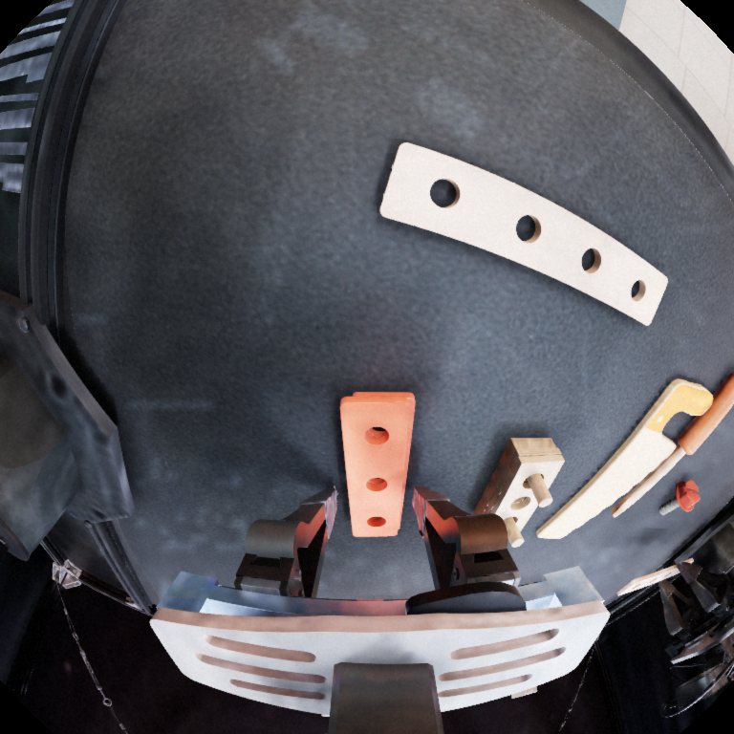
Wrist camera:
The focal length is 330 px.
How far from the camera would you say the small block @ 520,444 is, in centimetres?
16.5
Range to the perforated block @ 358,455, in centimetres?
15.9
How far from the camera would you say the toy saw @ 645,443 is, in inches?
6.7
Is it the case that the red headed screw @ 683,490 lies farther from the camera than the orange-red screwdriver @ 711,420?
yes
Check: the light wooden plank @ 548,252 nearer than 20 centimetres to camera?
yes
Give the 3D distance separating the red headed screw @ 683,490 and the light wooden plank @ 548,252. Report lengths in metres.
0.299
